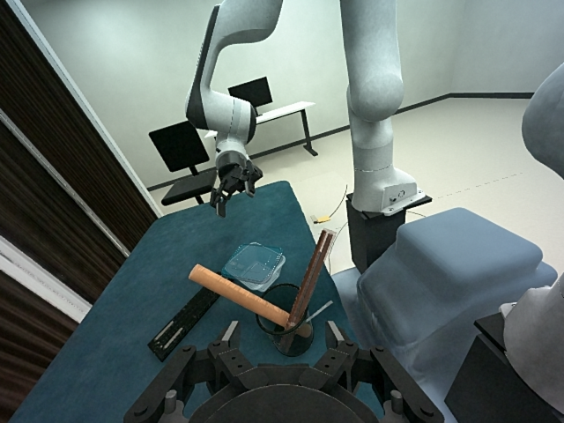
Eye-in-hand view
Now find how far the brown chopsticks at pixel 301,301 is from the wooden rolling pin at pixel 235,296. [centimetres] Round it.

11 cm

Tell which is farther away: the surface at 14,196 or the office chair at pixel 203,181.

the office chair at pixel 203,181

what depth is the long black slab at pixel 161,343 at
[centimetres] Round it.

45 cm

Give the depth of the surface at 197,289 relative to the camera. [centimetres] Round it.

57 cm

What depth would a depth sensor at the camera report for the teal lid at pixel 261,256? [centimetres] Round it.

52 cm

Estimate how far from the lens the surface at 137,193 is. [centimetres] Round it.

130 cm

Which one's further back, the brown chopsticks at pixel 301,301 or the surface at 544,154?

the brown chopsticks at pixel 301,301

